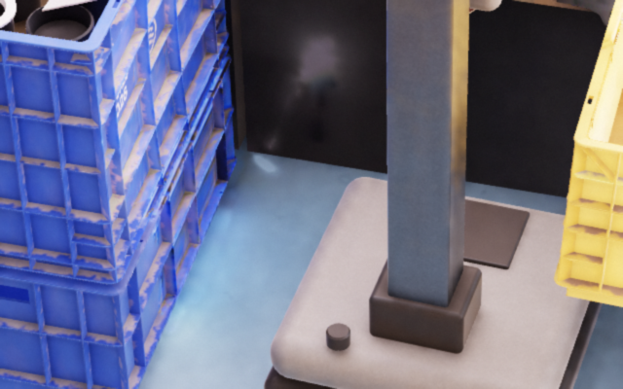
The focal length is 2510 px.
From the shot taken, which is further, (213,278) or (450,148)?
(213,278)

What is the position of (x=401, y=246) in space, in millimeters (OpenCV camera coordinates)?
(143, 83, 3974)

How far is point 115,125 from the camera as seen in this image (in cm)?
390.4

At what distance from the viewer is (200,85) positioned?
436.1cm

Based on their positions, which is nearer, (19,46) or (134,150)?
(19,46)

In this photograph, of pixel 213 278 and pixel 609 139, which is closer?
pixel 609 139

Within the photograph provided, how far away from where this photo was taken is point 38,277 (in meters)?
4.075

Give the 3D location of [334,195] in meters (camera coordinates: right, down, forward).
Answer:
(0.043, 0.003, 4.670)

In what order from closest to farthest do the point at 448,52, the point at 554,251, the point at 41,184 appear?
the point at 448,52
the point at 41,184
the point at 554,251

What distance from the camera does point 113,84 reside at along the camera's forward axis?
384.8 centimetres

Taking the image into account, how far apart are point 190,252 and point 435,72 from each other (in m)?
0.893

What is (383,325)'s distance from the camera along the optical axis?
13.380 ft

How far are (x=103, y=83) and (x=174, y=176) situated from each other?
43.8 cm

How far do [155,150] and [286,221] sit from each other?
0.517 meters

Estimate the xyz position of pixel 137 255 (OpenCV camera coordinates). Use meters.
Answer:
(-0.285, 0.100, 4.110)

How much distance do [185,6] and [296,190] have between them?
21.71 inches

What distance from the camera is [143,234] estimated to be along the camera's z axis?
4148 mm

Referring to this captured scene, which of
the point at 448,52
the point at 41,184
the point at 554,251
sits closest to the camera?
the point at 448,52

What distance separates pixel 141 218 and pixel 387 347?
45.5cm

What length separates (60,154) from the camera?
12.714 feet

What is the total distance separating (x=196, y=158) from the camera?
4.445 metres

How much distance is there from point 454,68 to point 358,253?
0.622 meters

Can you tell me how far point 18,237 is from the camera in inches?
159.39
